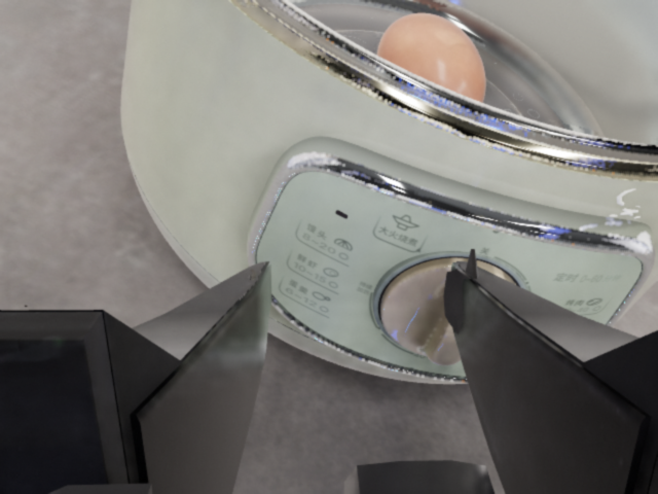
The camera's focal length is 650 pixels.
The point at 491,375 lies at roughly 11.1 cm from the camera.
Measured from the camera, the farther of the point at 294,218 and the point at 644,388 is the point at 294,218.
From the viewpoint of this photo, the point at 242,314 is 10.7 cm away.
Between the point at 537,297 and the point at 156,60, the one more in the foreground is the point at 537,297.
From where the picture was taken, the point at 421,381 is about 23.6 cm away.
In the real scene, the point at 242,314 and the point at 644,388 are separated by 6.1 cm, point to point.
